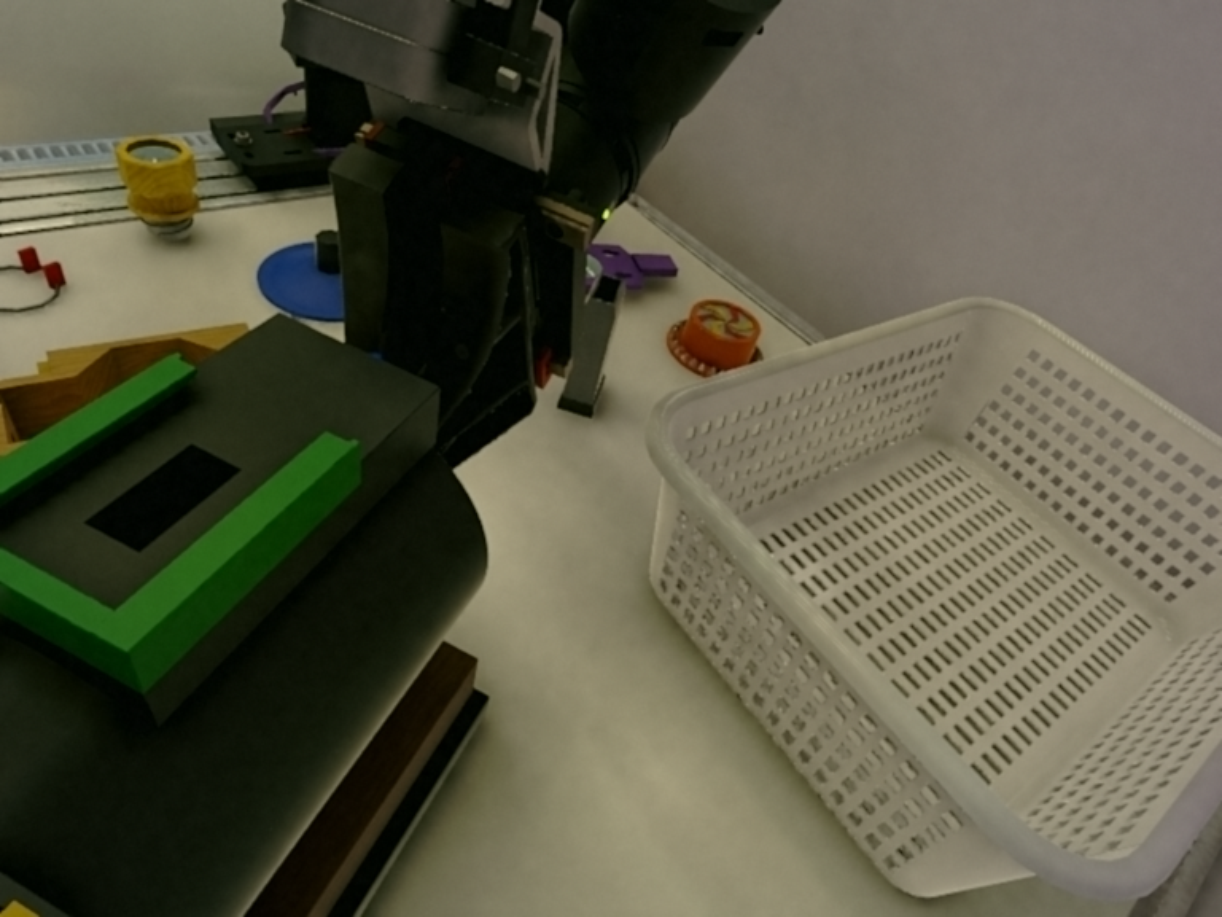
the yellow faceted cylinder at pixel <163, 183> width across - 51 mm.
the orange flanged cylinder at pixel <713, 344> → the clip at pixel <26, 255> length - 463 mm.
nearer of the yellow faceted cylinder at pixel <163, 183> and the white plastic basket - The white plastic basket.
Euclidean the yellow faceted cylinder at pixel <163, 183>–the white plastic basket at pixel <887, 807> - 573 mm.
